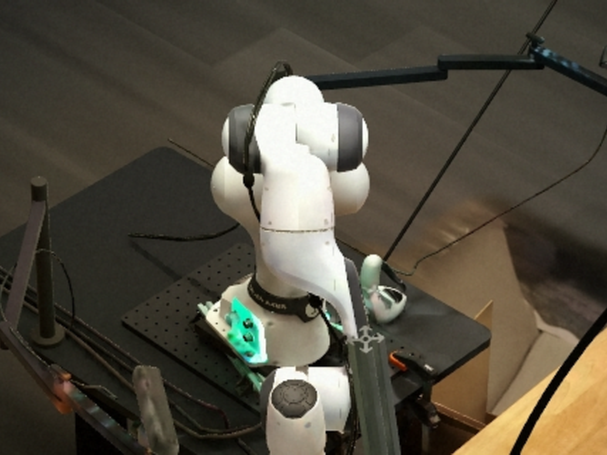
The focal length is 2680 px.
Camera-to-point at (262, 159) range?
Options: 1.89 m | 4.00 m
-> 4.00 m
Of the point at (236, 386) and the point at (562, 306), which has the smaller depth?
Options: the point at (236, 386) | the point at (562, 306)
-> the point at (236, 386)
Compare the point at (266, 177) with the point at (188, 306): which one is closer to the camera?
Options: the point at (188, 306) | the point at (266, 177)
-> the point at (266, 177)
